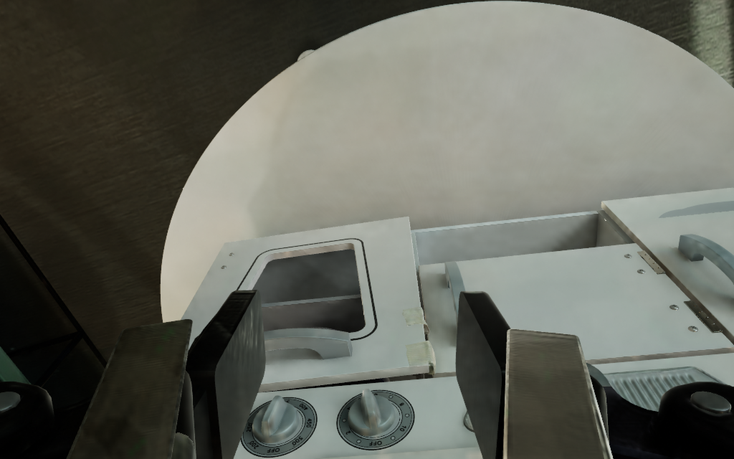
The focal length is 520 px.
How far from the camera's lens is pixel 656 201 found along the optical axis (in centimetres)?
65.3

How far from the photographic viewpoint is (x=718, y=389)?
0.243 feet

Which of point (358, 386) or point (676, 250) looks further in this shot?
point (676, 250)

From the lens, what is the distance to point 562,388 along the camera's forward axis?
5.9cm

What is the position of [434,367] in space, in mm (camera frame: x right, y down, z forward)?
(55, 112, 426)

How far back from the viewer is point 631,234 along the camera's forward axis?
1.954 ft

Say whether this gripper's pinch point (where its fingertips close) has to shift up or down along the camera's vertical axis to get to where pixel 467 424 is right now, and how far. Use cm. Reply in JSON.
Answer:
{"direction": "down", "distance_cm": 11.7}

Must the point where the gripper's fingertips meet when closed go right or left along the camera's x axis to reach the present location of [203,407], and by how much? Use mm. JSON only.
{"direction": "left", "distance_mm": 24}

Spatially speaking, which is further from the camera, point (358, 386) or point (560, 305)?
point (560, 305)

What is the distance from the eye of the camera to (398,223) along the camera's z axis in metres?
0.675

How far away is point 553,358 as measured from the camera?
66 millimetres

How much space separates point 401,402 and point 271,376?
11.6 centimetres

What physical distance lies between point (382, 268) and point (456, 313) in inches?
5.18

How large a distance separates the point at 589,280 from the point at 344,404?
278 mm

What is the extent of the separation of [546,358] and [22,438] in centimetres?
6.8

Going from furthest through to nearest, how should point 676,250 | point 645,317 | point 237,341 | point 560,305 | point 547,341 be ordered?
point 676,250, point 560,305, point 645,317, point 237,341, point 547,341

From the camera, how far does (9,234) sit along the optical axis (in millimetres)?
1617

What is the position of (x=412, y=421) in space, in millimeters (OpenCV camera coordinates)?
(34, 141, 386)

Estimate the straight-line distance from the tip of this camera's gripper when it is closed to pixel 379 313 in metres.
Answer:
0.381

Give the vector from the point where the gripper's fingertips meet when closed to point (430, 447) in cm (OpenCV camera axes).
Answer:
(4.6, 12.9, 23.9)

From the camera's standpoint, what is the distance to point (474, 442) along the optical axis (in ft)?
1.189

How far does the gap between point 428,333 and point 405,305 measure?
1.59 inches

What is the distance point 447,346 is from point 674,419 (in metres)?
0.399

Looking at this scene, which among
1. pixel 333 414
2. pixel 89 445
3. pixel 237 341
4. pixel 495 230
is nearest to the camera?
pixel 89 445

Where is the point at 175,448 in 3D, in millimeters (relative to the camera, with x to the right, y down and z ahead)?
(-20, 22, 54)

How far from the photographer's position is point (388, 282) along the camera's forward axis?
549 mm

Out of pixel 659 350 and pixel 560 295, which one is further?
pixel 560 295
